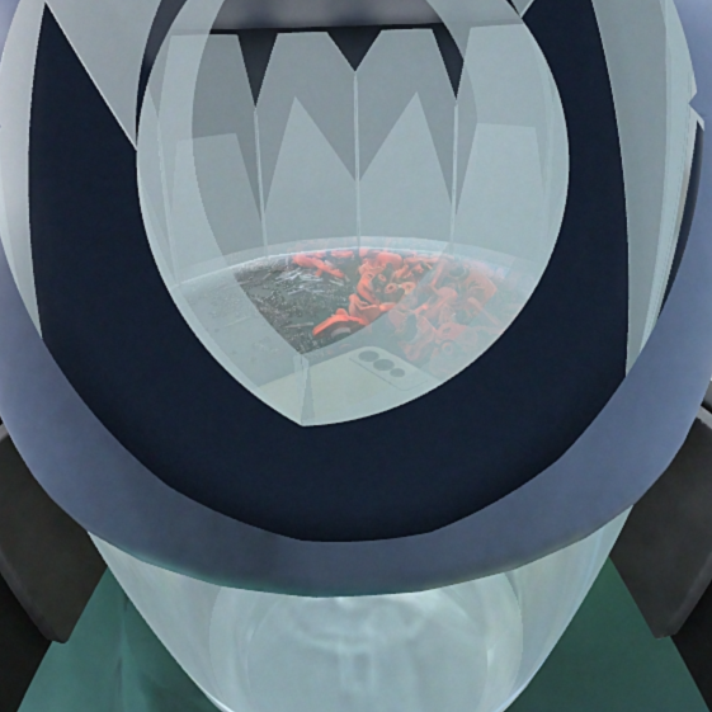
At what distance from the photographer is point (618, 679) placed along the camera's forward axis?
0.101m

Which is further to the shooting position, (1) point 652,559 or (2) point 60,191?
(1) point 652,559

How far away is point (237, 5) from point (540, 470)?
0.221ft

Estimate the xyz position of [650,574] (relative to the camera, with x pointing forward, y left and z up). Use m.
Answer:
(0.041, -0.037, -0.026)

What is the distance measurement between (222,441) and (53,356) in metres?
0.012

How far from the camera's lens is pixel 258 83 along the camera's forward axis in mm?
66

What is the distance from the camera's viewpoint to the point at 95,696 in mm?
99

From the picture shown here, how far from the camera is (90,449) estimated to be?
0.052 feet

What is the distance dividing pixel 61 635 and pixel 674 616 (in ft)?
0.244

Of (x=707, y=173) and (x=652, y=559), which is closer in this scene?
(x=707, y=173)

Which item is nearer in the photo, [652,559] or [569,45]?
[569,45]

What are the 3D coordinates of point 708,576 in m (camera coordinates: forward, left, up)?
(0.032, -0.039, -0.023)

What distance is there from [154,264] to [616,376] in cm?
2.3

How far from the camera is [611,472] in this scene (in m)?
0.018

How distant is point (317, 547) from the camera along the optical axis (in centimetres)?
1.7

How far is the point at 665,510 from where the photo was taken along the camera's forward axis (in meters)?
0.040

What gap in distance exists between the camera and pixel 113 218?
0.050 ft

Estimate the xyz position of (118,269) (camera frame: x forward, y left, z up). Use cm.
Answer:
(1.6, 1.0, 0.4)

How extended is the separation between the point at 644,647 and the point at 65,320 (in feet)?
0.600

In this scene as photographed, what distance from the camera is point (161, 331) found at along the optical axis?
0.056ft
